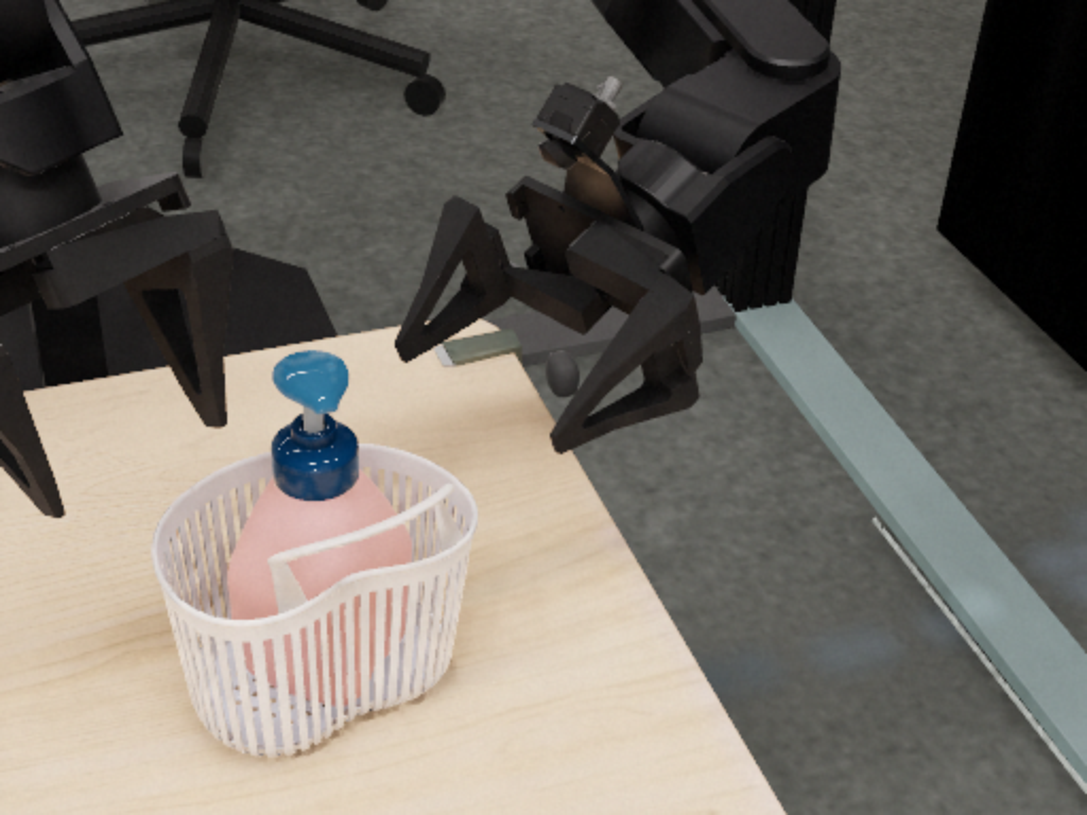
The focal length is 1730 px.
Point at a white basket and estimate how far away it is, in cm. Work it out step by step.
Location: (211, 661)
Opposite edges: (174, 633), (471, 548)
Size in the image = √((471 - 174)² + (633 - 548)²) = 309 px
Real size ≈ 13.1 cm
Distance = focal length · real size / size in the image = 1730 · 13.1 / 309 = 73.3 cm
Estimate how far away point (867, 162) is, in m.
2.468
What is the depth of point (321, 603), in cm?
72.1
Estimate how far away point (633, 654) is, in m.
0.829
